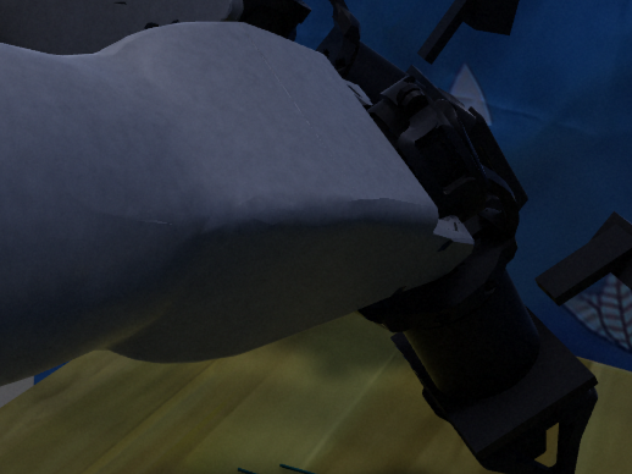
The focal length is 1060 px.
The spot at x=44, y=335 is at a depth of 27.7cm.
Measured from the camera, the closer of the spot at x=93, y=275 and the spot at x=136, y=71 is the spot at x=93, y=275.
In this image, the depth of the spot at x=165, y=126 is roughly 31.6cm.
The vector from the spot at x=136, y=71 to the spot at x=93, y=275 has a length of 7.9cm.
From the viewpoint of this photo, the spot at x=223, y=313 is 35.4cm away.
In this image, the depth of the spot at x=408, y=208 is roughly 38.1cm.
